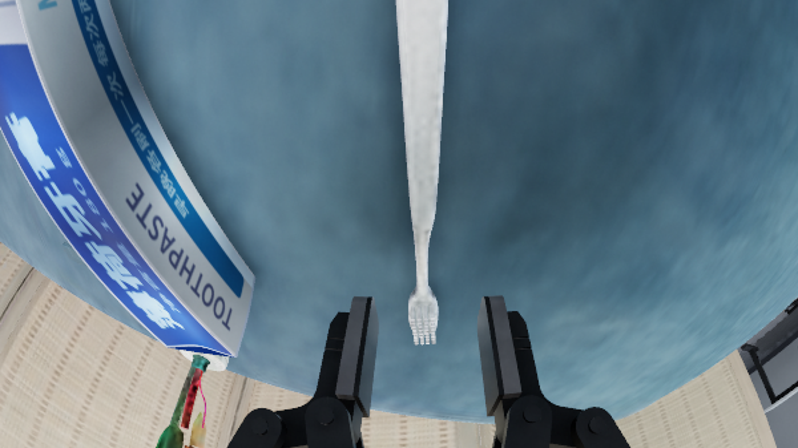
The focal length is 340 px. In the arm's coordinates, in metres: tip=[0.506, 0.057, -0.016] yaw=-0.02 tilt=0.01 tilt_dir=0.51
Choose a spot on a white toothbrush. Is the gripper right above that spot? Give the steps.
White toothbrush: at (414, 9)
Going straight down, the gripper lands at: (427, 260)
Offset right in the image ≈ -0.004 m
Offset up in the image ≈ 0.094 m
Image right, in the arm's axes = (cos(yaw), sin(yaw)) = (cos(-0.02), sin(-0.02)) = (1.000, -0.020)
Image up, in the arm's axes = (-sin(yaw), cos(yaw)) = (0.020, 1.000)
Move = offset right * image right + offset up * image up = -0.004 * (1.000, -0.020) + 0.094 * (0.020, 1.000) = (-0.002, 0.094) m
New position = tip + move = (0.506, 0.057) + (-0.002, 0.094) = (0.504, 0.151) m
Length of the move = sqrt((-0.002)^2 + 0.094^2) = 0.094 m
Lined up (within 0.02 m)? 0.094 >= 0.02, so no
